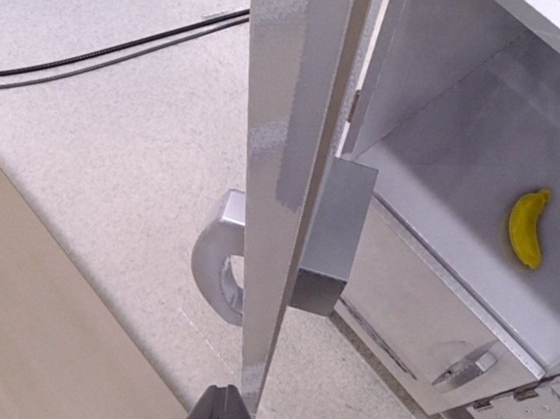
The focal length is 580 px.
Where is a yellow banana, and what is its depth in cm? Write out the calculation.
Location: (521, 236)
Edges: (521, 261), (532, 193)
Size in the image = sqrt((532 - 521)**2 + (261 - 193)**2) = 69 px
True size ~ 5.8 cm
Distance = focal length * true size / size in the image = 580 * 5.8 / 69 = 48.8 cm
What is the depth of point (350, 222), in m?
0.344
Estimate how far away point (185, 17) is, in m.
1.046
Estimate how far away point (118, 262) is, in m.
0.882
